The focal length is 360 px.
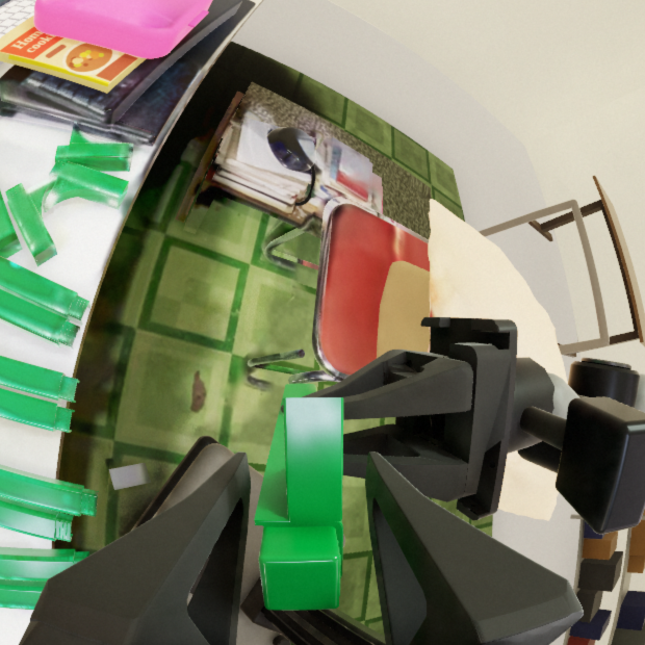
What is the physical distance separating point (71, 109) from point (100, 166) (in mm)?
63

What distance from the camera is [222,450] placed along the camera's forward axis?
749 millimetres

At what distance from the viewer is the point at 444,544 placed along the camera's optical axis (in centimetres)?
5.3

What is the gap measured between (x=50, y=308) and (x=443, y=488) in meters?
0.262

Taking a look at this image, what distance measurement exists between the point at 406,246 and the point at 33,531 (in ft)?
2.885

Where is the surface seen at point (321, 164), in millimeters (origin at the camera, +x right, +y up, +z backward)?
(-3, 412, -883)

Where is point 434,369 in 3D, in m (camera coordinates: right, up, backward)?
(0.047, -0.020, -0.147)

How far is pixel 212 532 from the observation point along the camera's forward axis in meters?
0.066

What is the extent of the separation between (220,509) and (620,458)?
0.118 m

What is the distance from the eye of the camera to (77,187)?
0.737 feet

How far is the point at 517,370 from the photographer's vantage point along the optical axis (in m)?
0.173

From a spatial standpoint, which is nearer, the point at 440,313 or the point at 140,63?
the point at 140,63

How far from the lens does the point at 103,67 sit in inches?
8.57

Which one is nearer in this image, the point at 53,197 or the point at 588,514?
the point at 588,514

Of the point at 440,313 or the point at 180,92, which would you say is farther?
the point at 440,313

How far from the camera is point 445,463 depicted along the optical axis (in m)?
0.142

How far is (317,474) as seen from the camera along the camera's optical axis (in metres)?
0.067
